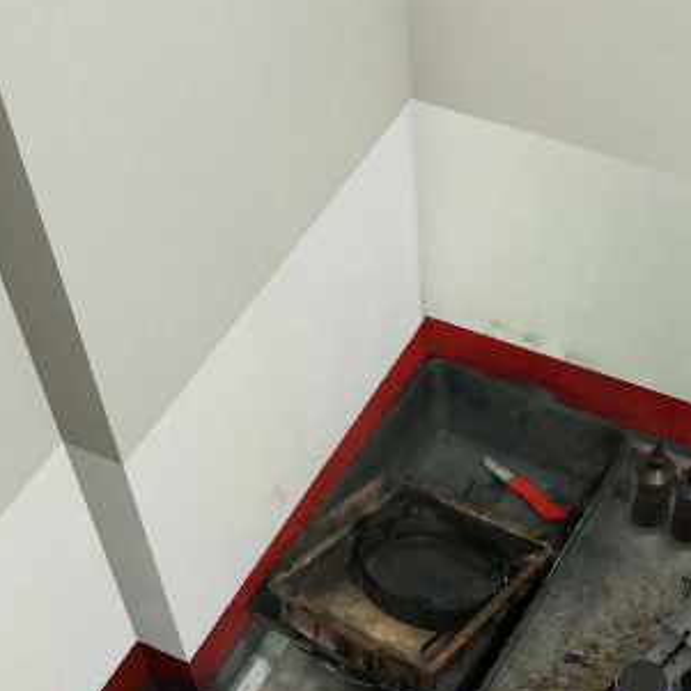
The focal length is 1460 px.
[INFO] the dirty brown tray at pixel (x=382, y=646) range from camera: 1.93 meters
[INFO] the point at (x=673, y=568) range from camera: 2.23 meters
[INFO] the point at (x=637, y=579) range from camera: 2.22 meters
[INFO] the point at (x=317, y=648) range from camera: 2.04 meters
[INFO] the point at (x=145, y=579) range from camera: 1.85 meters
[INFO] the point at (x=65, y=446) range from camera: 1.70 meters
